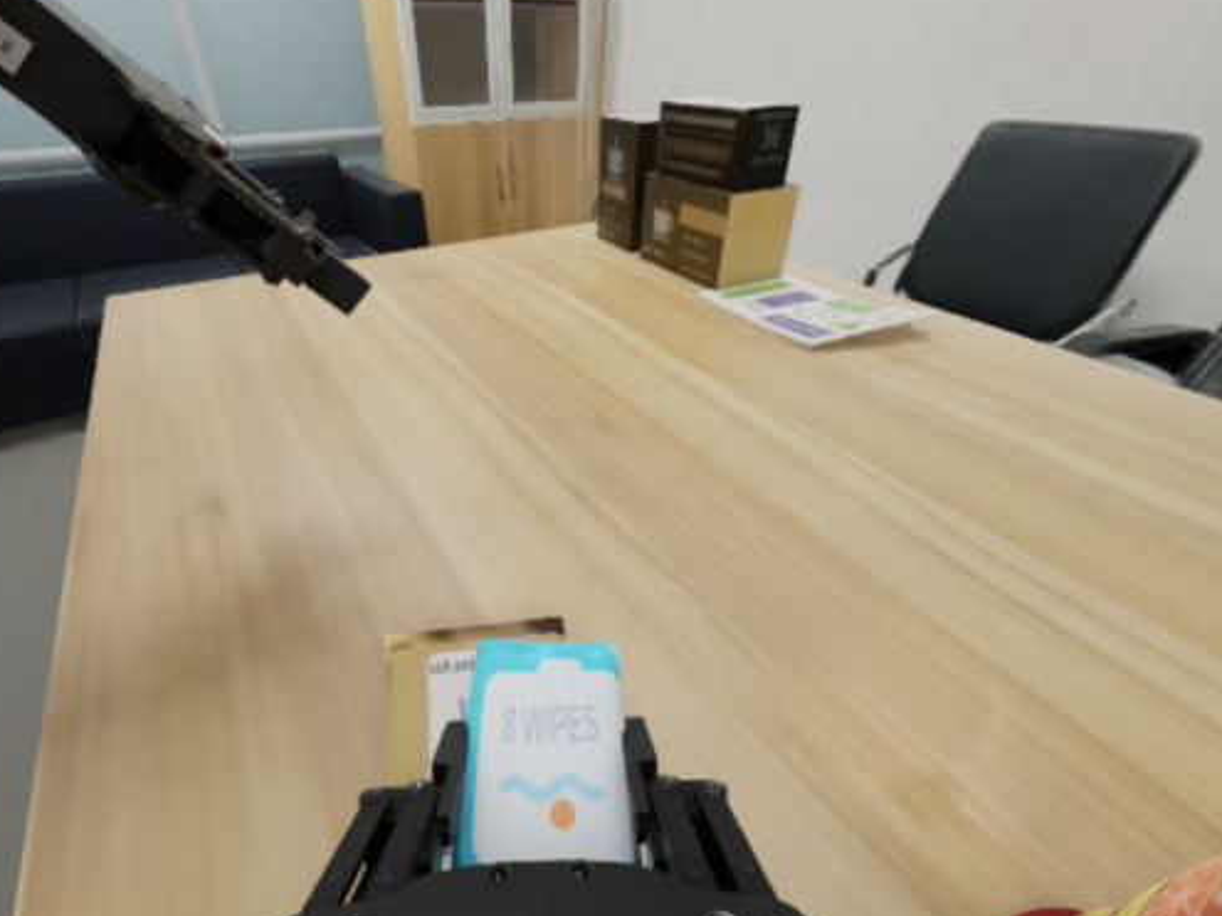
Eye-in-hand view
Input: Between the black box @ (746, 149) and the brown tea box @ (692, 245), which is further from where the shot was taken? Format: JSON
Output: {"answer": "brown tea box"}
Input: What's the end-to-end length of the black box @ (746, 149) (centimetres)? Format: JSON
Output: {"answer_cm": 14.3}
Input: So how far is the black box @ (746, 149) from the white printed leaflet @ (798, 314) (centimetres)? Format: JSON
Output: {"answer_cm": 16.9}
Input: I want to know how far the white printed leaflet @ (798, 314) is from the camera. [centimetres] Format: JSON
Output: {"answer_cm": 58.5}
